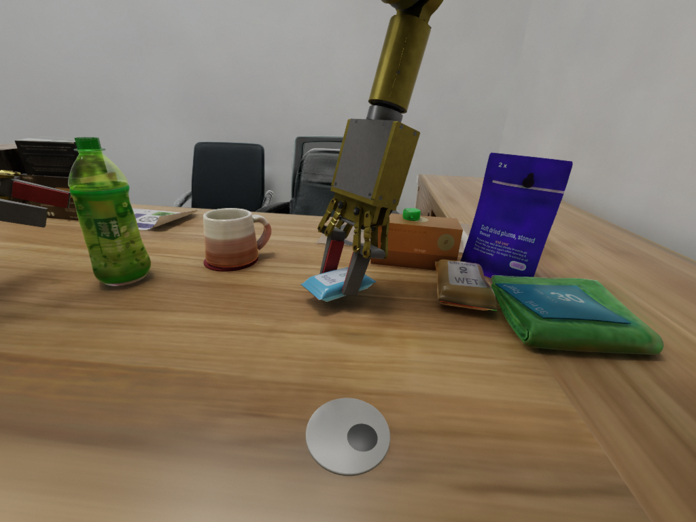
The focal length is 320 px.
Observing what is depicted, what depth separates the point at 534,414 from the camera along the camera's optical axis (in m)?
0.281

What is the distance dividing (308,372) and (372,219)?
7.19 inches

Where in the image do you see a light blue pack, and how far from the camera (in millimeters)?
(321,286), 407 millimeters

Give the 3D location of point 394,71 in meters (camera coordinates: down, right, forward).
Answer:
(-0.208, 0.051, 0.351)

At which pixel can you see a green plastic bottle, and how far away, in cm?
[108,206], 41.0 cm

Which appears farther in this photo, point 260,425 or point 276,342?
point 276,342

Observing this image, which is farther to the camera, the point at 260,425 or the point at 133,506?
the point at 260,425

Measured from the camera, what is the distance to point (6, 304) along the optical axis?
1.322 feet

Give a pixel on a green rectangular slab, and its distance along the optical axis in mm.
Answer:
(547, 334), 350 mm

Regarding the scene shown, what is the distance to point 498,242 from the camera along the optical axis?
1.687 ft

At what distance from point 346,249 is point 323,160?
0.827 m

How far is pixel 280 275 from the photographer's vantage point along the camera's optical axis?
1.656 feet

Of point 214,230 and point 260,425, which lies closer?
point 260,425

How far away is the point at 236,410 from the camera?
274mm

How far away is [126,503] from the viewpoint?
20.6 centimetres

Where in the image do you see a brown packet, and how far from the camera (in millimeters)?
(453, 289), 427 millimeters

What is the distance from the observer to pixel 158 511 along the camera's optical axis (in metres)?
0.203

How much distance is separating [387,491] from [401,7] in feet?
1.471

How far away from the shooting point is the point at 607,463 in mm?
243

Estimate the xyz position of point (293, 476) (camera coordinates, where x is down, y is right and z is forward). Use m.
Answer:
(0.152, -0.038, 0.226)

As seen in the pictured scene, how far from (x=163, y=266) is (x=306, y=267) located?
0.753 feet
